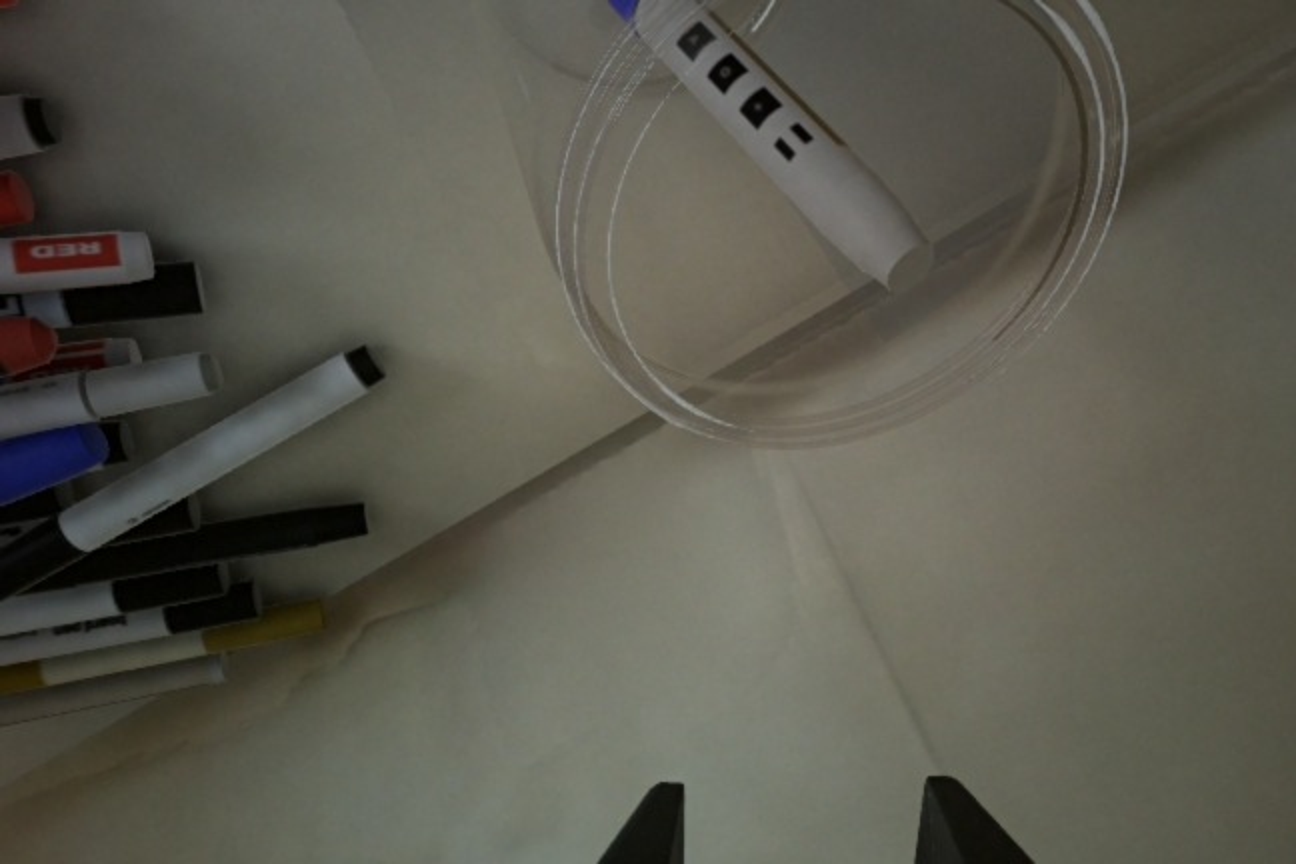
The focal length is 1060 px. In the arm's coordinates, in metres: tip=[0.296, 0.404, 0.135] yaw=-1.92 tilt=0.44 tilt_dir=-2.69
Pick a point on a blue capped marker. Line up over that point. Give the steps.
Blue capped marker: pixel (851, 203)
Where the gripper would land: (624, 345)
Gap right in the picture ~ 0.057 m
Gap up in the picture ~ -0.006 m (as if seen from straight overhead; perspective puts the point's pixel above the landing spot)
Picture right, in the arm's axes = (cos(yaw), sin(yaw)) = (cos(-1.92), sin(-1.92)) = (-0.342, -0.940)
Picture up, in the arm's axes = (-sin(yaw), cos(yaw)) = (0.940, -0.342)
Move = gap right * picture right + gap up * picture up = 0.057 * (-0.342, -0.940) + (-0.006) * (0.940, -0.342) = (-0.025, -0.052) m
New position = tip + move = (0.296, 0.404) + (-0.025, -0.052) = (0.271, 0.352) m
Distance to move = sqrt((-0.025)**2 + (-0.052)**2) = 0.058 m
Already lined up (within 0.02 m)? 0.058 >= 0.02, so no
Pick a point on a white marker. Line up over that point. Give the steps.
White marker: pixel (29, 409)
Where the gripper would land: (624, 345)
Gap right in the picture ~ -0.146 m
Gap up in the picture ~ -0.098 m
Picture right, in the arm's axes = (cos(yaw), sin(yaw)) = (cos(-1.92), sin(-1.92)) = (-0.342, -0.940)
Picture up, in the arm's axes = (-sin(yaw), cos(yaw)) = (0.940, -0.342)
Move = gap right * picture right + gap up * picture up = -0.146 * (-0.342, -0.940) + (-0.098) * (0.940, -0.342) = (-0.042, 0.171) m
New position = tip + move = (0.296, 0.404) + (-0.042, 0.171) = (0.254, 0.575) m
Distance to move = sqrt((-0.042)**2 + 0.171**2) = 0.176 m
Already lined up (within 0.02 m)? 0.176 >= 0.02, so no
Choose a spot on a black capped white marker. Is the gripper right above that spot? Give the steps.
Black capped white marker: pixel (153, 483)
Where the gripper would land: (624, 345)
Gap right in the picture ~ -0.127 m
Gap up in the picture ~ -0.137 m
Picture right, in the arm's axes = (cos(yaw), sin(yaw)) = (cos(-1.92), sin(-1.92)) = (-0.342, -0.940)
Picture up, in the arm's axes = (-sin(yaw), cos(yaw)) = (0.940, -0.342)
Move = gap right * picture right + gap up * picture up = -0.127 * (-0.342, -0.940) + (-0.137) * (0.940, -0.342) = (-0.085, 0.166) m
New position = tip + move = (0.296, 0.404) + (-0.085, 0.166) = (0.211, 0.570) m
Distance to move = sqrt((-0.085)**2 + 0.166**2) = 0.186 m
Lined up (within 0.02 m)? 0.186 >= 0.02, so no
